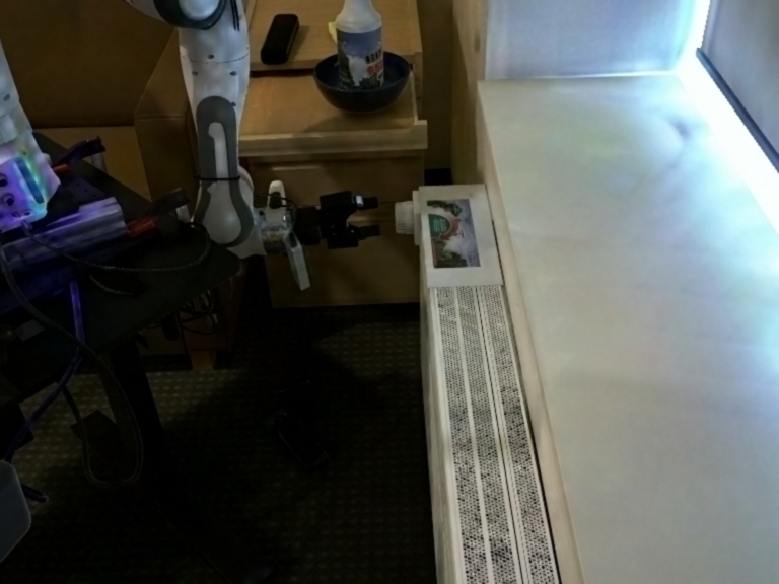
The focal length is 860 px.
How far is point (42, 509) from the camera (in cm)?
182.2
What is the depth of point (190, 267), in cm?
121.4
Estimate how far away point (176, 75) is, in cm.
181.2
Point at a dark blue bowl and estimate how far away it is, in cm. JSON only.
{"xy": [393, 79], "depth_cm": 170.9}
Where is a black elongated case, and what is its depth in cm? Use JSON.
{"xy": [278, 43], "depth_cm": 177.4}
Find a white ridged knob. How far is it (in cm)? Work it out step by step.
Position in the image: (407, 212)
Endpoints: (403, 201), (405, 234)
Apparent size = √((405 − 403)² + (234 − 201)²) = 33 px
Real size ≈ 5.9 cm
Distance from the camera = focal length × real size / apparent size = 860 × 5.9 / 33 = 153.8 cm
